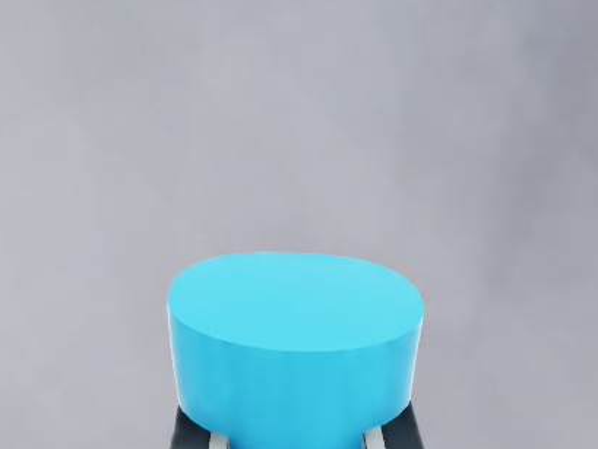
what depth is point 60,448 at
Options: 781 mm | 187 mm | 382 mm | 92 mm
187 mm
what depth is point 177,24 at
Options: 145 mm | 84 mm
145 mm
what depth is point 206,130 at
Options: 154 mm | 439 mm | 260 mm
154 mm
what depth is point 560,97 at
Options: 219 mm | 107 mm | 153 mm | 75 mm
153 mm
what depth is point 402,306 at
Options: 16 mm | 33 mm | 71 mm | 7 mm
71 mm
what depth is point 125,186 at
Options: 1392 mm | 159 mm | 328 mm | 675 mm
159 mm
